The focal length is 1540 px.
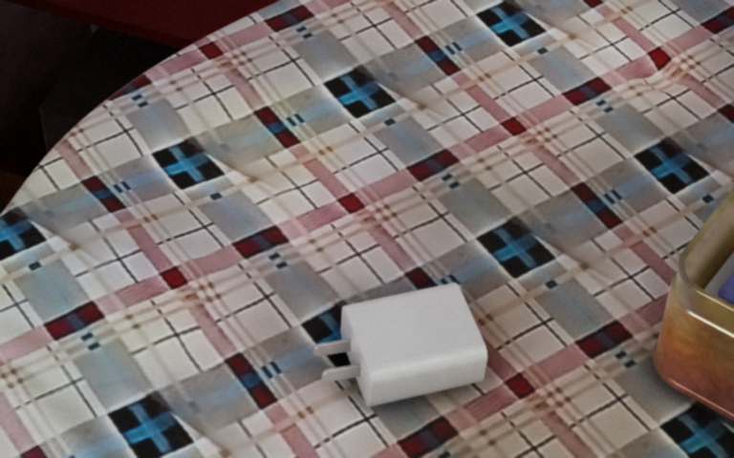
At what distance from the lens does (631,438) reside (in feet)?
1.87

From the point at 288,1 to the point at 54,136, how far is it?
1.596 ft

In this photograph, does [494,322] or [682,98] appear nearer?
[494,322]

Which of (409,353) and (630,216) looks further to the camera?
(630,216)

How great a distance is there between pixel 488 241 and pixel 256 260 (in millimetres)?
96

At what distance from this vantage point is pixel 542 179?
2.154 ft

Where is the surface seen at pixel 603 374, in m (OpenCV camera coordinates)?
(0.091, 0.056, 0.590)

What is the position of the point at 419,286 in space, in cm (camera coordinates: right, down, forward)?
(2.1, 2.3, 61.7)

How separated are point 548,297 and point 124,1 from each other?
53.6 centimetres

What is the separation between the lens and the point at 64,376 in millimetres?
566

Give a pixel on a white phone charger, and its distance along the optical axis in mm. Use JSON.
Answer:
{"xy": [392, 336], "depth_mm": 570}

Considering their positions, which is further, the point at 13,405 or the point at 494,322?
the point at 494,322

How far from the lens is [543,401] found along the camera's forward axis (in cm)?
58.1

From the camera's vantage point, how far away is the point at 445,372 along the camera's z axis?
569 mm

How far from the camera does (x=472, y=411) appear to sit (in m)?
0.58

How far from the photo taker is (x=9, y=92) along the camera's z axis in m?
1.25

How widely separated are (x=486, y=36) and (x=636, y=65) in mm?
70

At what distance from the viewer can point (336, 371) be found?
1.864 ft
